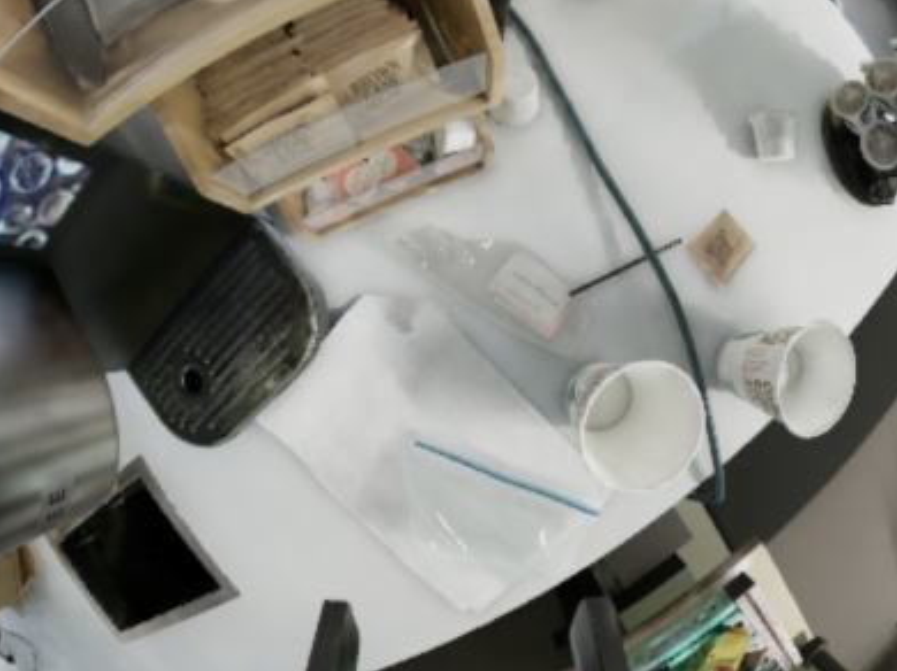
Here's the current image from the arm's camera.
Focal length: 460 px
how far is the coffee cup at (753, 364) in front of gripper along the direction its pointing
Report lengths in mm. Answer: 203 mm
How far away from the fingertips is the brown sugar packet at (716, 258) in mm? Answer: 376 mm
alignment move for the spot at pixel (10, 414) in mm? Answer: Left by 182 mm / up by 26 mm
